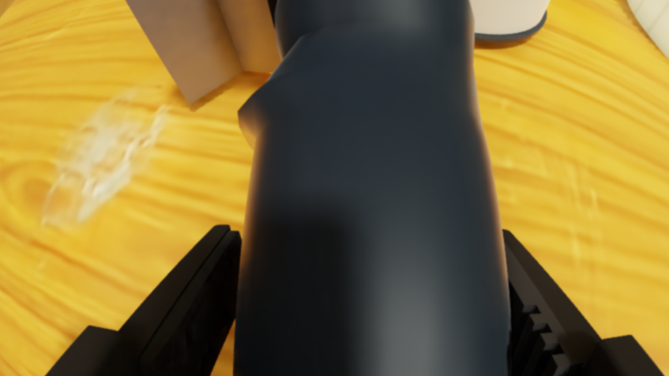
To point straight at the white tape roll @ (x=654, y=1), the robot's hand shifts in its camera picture up.
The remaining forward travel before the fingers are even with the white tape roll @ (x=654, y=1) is 107 mm.
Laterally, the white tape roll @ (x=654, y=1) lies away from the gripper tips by 171 mm to the right.
